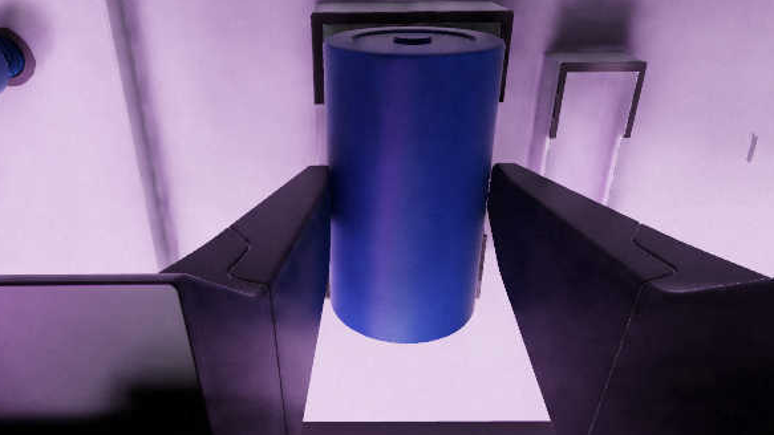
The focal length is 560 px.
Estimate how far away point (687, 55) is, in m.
0.129
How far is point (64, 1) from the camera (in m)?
0.116
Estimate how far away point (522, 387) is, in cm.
17.7
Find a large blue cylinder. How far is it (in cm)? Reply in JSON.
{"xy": [402, 256], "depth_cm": 10.5}
